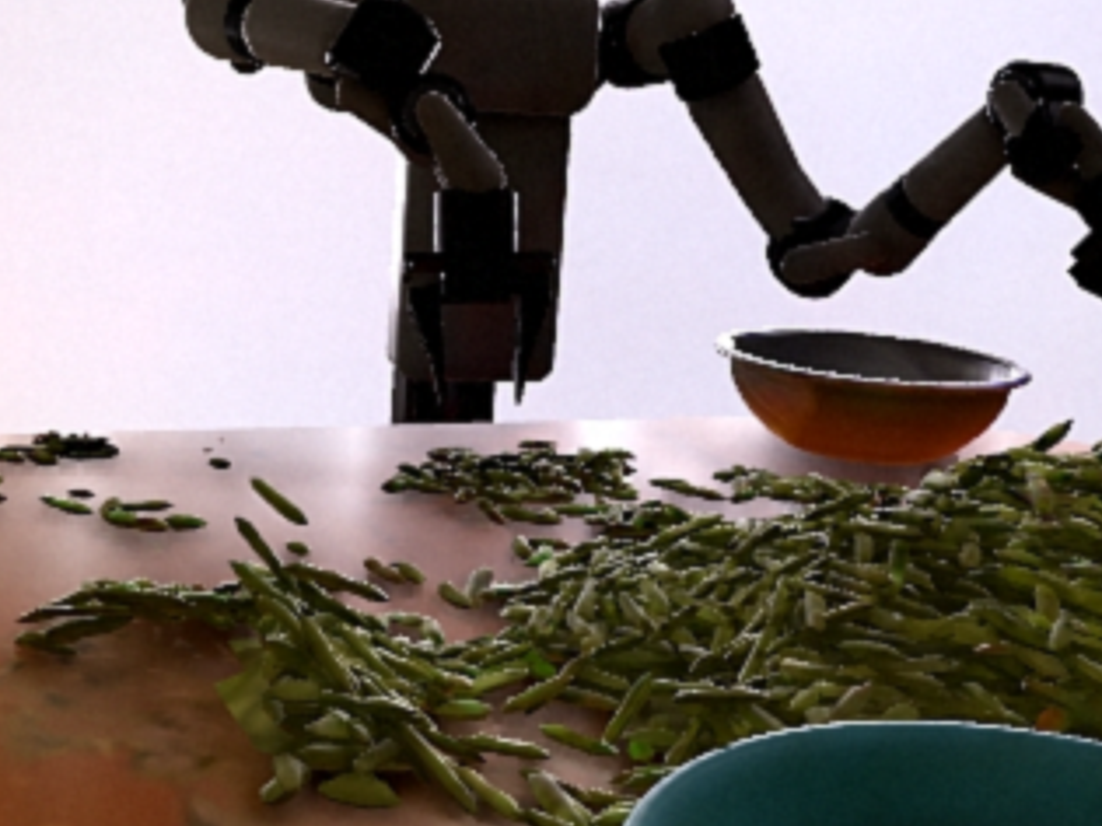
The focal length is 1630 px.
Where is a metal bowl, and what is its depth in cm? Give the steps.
Location: (904, 414)
Opposite edges: (735, 382), (1003, 412)
Size in the image = √((1003 - 735)² + (412 - 382)²) = 270 px
True size ≈ 20.3 cm
Distance = focal length × true size / size in the image = 1630 × 20.3 / 270 = 122.6 cm
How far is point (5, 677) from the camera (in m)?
0.72
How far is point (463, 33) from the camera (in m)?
1.59
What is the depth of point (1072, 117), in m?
1.36
